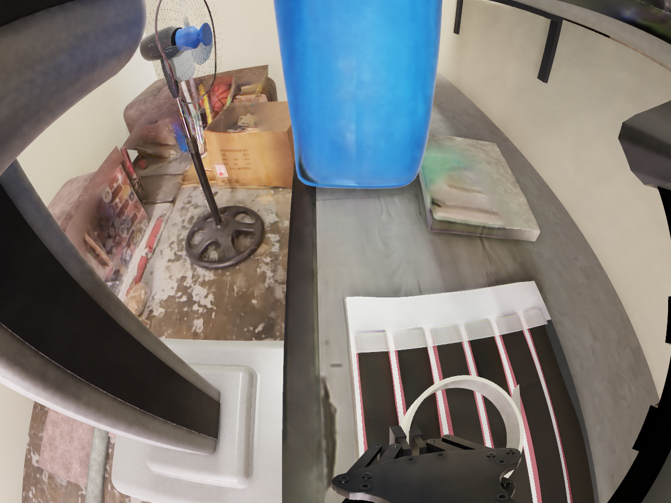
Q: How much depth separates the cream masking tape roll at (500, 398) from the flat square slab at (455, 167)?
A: about 23.5 centimetres
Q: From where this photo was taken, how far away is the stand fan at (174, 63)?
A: about 68.4 centimetres
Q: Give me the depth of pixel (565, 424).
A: about 18.8 centimetres
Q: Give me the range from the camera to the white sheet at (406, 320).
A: about 27.1 centimetres
